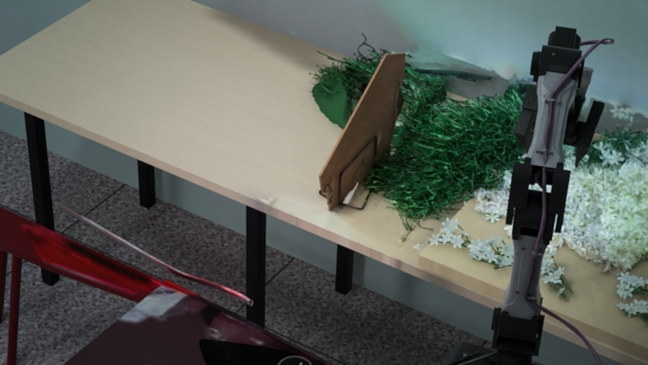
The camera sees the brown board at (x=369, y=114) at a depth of 3.0 meters.
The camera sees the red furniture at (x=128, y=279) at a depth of 3.2 meters.
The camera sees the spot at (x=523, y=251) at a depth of 2.3 meters.
